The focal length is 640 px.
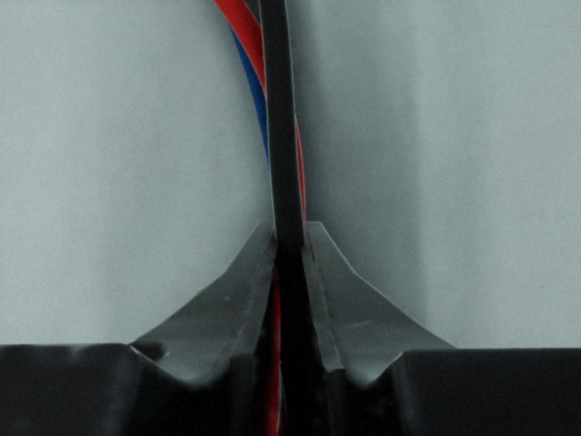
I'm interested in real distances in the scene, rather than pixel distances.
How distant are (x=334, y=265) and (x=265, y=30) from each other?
0.181ft

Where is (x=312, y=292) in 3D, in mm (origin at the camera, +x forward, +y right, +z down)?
(101, 4, 12)

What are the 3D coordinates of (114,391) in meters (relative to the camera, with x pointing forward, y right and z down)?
(0.035, -0.009, 0.009)

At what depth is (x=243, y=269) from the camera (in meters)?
0.111

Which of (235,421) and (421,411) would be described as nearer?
(421,411)

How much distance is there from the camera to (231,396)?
0.072 metres

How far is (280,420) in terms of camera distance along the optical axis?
13.4 cm

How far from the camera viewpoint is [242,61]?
0.154m

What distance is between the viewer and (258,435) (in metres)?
0.083

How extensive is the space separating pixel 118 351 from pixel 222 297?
0.062 m

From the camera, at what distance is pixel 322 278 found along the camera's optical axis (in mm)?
107

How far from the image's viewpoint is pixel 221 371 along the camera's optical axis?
0.068 metres

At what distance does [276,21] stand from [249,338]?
7.9 cm

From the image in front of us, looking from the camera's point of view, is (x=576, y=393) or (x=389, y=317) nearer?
(x=576, y=393)

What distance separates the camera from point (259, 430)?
0.084 m

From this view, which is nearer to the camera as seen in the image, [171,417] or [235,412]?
[171,417]

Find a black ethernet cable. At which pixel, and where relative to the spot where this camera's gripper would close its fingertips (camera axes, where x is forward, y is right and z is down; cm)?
[291,208], offset (-1.6, 0.1, -0.2)

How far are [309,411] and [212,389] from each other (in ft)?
0.208
